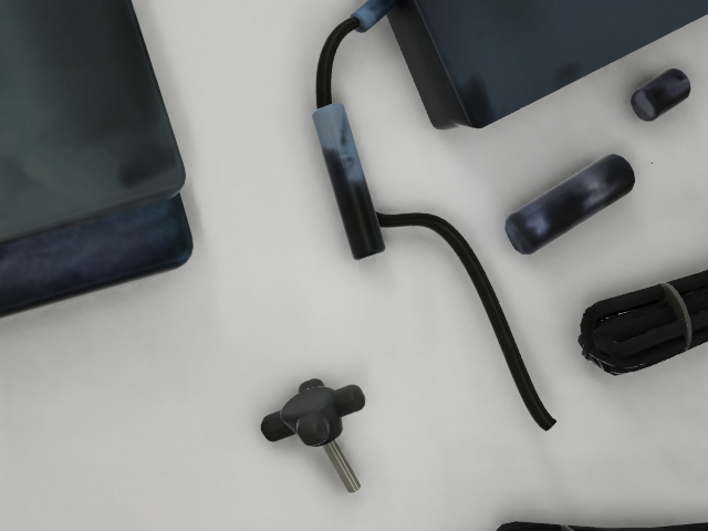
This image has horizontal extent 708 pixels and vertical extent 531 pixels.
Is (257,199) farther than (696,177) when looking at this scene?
No

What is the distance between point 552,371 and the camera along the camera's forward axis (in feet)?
4.034

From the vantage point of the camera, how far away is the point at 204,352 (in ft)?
3.793

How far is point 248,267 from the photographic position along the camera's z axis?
1.171 meters

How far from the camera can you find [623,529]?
1.208m

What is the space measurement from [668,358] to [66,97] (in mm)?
311

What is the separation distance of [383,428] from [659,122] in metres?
0.202

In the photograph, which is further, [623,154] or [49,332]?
[623,154]

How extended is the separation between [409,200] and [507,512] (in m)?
0.139

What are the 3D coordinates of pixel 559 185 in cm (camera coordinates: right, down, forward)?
(8.9, -3.5, 123.3)

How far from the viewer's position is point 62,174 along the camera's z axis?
109.9 cm

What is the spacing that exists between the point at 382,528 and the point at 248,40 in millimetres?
210

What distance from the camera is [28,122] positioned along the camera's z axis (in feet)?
3.598

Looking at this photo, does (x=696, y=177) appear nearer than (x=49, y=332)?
No

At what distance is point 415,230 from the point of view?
1.210 meters

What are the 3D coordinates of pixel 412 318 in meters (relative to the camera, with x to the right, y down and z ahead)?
(0.025, 0.022, 1.202)

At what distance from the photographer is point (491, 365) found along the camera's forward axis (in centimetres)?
121.6
